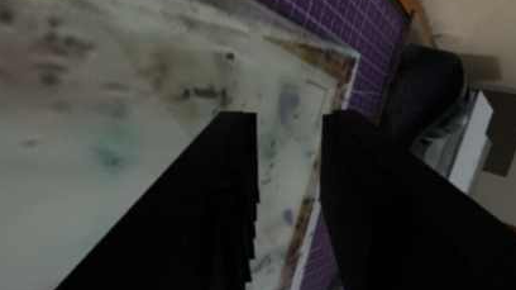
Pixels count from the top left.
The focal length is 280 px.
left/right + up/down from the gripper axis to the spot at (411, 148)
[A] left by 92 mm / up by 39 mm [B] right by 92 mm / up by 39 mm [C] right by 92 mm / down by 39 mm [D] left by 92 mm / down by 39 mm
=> C
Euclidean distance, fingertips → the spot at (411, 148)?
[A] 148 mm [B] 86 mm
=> A
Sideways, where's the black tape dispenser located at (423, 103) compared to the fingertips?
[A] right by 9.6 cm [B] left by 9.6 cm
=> A
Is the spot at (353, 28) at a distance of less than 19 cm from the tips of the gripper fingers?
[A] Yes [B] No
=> A
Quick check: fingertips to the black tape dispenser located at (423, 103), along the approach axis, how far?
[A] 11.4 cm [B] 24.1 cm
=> A
